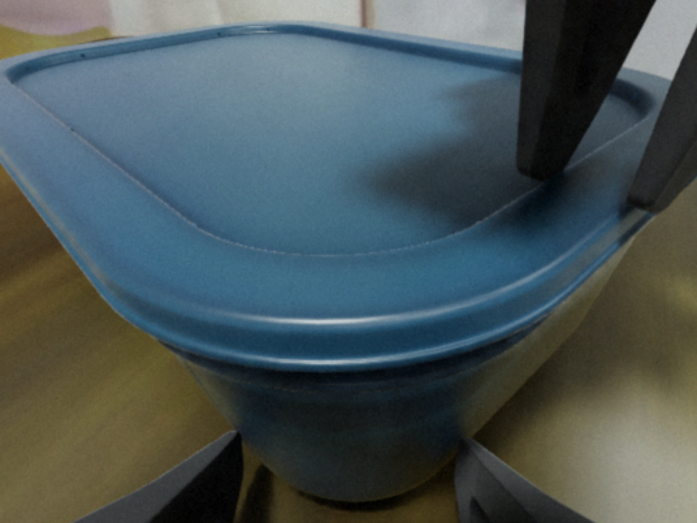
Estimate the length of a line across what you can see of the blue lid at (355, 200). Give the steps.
Actual span ≈ 12.8 cm
Edge pixels: (3, 166), (640, 229)
Apparent span = √((640 - 3)² + (229 - 166)²) = 640 px
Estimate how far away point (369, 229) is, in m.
0.076
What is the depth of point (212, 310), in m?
0.055
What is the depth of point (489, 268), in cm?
6.0
